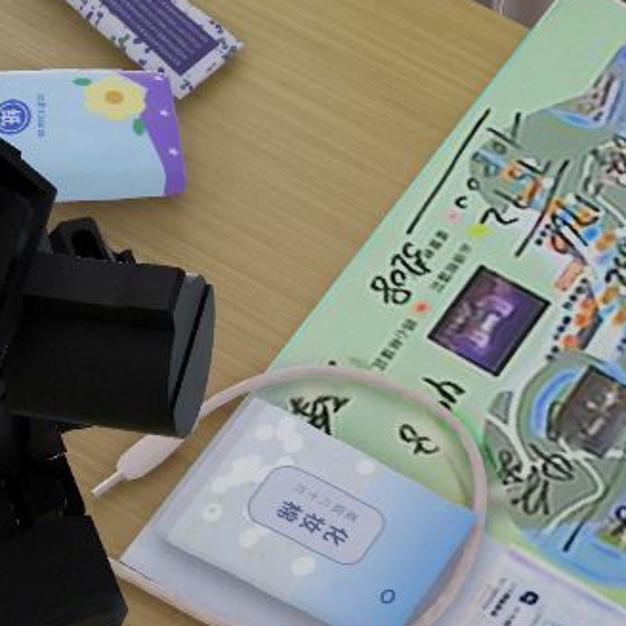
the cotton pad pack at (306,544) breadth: 0.4 ft.
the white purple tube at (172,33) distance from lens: 5.7 ft.
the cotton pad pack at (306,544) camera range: 5.2 ft.
